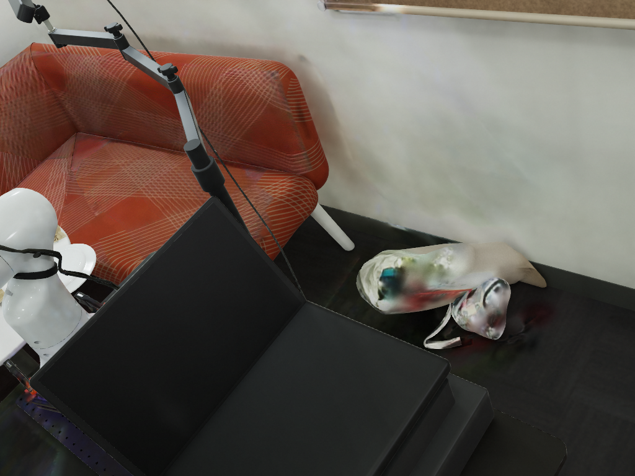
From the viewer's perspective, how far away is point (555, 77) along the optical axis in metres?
1.55

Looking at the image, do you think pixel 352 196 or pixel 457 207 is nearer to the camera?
pixel 457 207

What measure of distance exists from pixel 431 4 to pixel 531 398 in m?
1.07

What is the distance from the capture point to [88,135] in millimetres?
2731

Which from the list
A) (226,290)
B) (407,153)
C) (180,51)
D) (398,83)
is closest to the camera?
(226,290)

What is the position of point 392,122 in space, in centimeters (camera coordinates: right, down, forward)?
(21.7, -33.6, 199.6)

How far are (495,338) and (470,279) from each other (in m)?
0.19

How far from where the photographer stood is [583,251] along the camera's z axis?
1.92 metres

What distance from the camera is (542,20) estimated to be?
1.42 meters

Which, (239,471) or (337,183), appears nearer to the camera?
(239,471)

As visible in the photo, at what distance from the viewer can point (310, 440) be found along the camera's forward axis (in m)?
0.94

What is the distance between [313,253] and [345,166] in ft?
1.32

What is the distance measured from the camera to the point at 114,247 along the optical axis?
2.14m

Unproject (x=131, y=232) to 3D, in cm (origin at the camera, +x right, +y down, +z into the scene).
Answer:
(-58.6, -1.9, 217.1)

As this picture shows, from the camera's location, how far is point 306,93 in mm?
2136

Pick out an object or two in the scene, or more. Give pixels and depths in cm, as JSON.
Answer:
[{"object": "plastic bag", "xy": [482, 306], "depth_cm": 202.9}, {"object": "dark box", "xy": [296, 380], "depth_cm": 102.1}]

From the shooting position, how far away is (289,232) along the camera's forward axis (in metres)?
2.11

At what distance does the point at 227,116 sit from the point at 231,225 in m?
1.16
